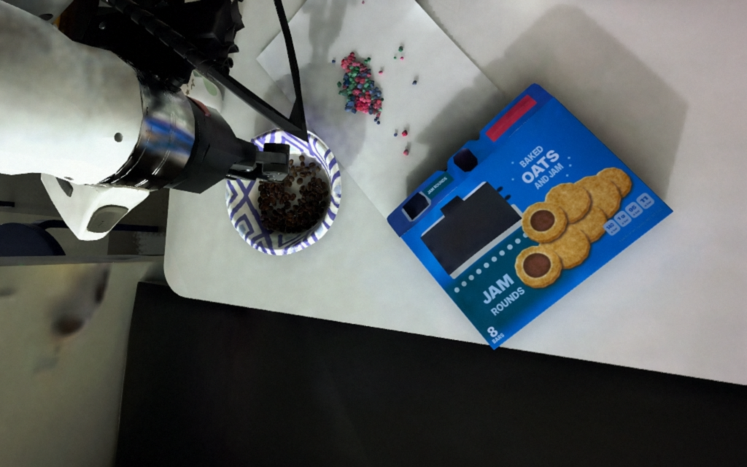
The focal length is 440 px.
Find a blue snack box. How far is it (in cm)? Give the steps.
Pixel: (475, 241)
Opposite edges: (439, 284), (605, 145)
Size in the image = √((605 − 439)² + (284 − 145)²) = 217 px
Physical size ≈ 19.7 cm
Depth = focal length × physical size / size in the image = 440 × 19.7 / 217 = 39.9 cm
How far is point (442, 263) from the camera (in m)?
0.441
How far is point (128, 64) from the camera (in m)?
0.280
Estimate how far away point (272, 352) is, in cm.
84.6
